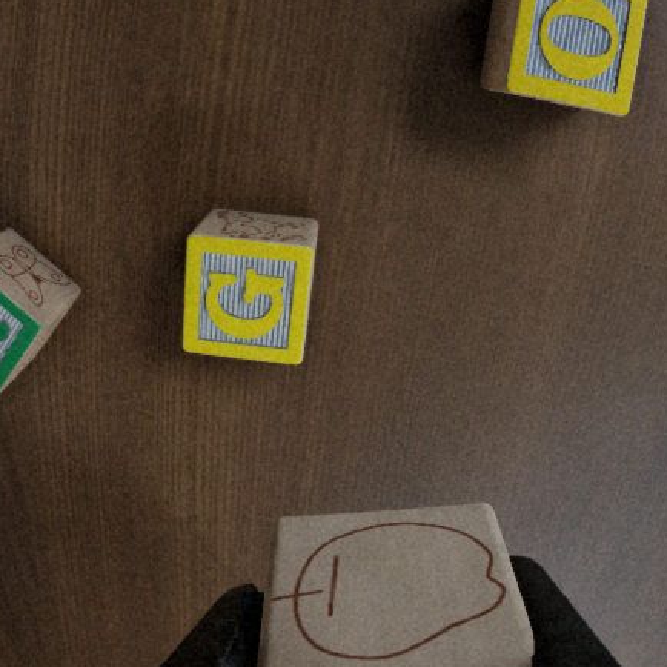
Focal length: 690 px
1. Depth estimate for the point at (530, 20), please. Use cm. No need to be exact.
roughly 13 cm
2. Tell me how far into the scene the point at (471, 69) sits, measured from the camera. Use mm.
roughly 165 mm
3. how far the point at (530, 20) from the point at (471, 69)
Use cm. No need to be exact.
roughly 3 cm
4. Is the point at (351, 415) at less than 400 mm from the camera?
yes
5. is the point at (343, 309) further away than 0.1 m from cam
yes
